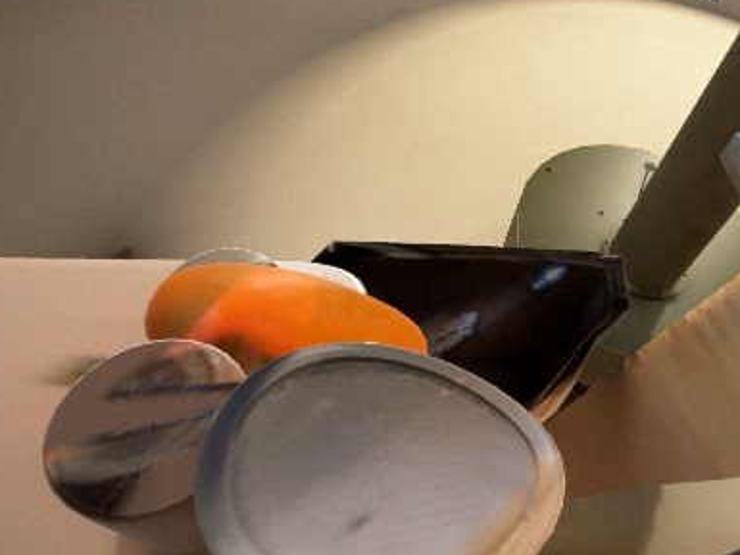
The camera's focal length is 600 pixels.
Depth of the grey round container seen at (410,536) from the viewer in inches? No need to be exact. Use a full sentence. The camera depth at the grey round container seen at (410,536) is 9 in.
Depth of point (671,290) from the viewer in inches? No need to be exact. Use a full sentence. The camera depth at point (671,290) is 46 in.
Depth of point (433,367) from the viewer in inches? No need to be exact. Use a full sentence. The camera depth at point (433,367) is 10 in.
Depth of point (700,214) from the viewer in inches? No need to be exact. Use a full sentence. The camera depth at point (700,214) is 38 in.
